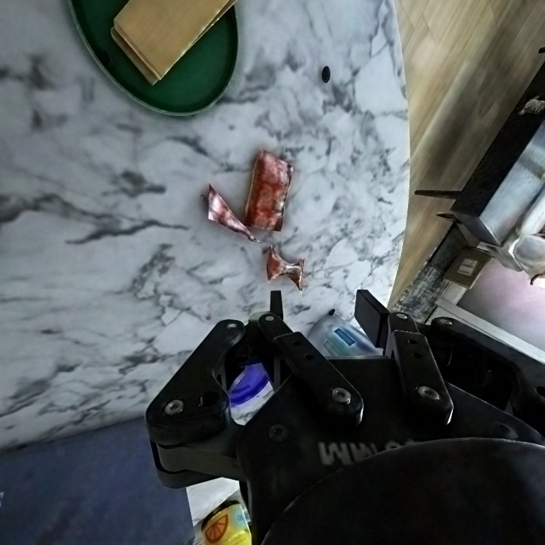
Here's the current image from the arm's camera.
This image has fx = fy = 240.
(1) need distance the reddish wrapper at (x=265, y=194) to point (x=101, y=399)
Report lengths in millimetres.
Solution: approximately 246 millimeters
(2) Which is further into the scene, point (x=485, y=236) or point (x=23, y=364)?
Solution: point (x=485, y=236)
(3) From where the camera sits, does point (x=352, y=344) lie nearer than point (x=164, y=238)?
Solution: no
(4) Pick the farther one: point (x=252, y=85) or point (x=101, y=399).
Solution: point (x=101, y=399)
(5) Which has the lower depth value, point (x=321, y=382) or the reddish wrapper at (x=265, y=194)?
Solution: point (x=321, y=382)
